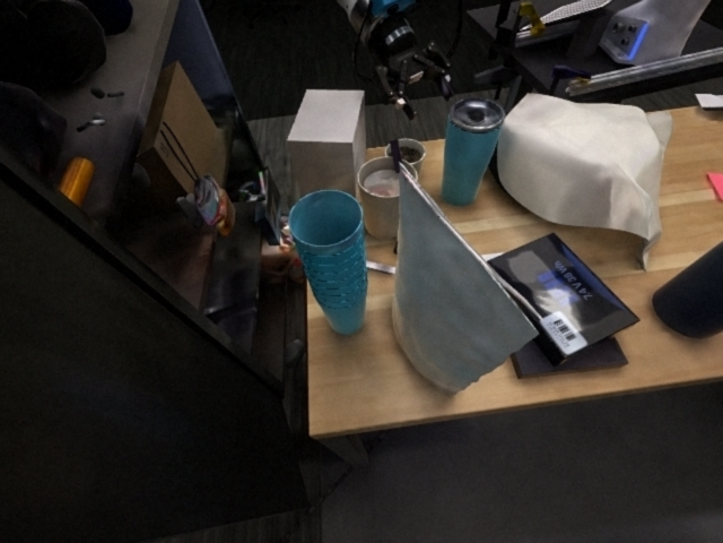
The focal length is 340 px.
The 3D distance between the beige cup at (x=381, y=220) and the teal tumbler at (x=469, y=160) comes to 17.8 cm.
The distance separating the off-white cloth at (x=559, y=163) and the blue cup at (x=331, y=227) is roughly 39.2 cm.
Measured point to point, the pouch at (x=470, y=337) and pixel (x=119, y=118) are 78.6 cm apart.
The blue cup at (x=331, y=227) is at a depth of 41.6 cm.
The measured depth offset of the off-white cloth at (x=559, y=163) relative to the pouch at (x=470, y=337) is 20.6 cm.
